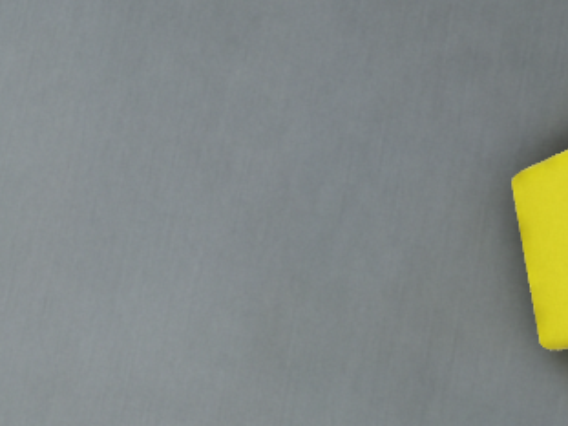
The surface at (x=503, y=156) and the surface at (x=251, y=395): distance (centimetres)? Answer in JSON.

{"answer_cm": 5.6}

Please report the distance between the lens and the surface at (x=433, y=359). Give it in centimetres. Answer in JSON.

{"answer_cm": 21.4}

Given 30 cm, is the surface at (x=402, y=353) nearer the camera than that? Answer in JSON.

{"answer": true}

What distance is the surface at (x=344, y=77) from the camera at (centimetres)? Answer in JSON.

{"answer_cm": 22.6}

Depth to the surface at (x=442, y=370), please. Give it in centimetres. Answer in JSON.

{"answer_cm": 21.3}

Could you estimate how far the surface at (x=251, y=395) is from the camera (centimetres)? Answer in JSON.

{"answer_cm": 22.3}

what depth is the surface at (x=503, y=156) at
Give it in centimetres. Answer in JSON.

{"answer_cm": 21.6}

